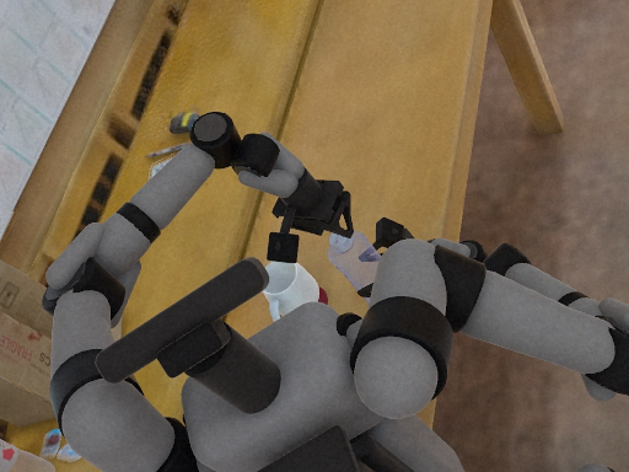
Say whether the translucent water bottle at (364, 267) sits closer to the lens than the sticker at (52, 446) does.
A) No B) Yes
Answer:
B
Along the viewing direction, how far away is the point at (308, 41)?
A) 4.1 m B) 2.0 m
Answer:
B
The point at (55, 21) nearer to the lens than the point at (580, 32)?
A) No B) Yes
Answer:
B
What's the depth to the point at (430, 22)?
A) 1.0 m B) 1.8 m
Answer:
B
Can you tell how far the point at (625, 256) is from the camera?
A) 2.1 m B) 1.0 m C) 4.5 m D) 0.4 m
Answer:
A
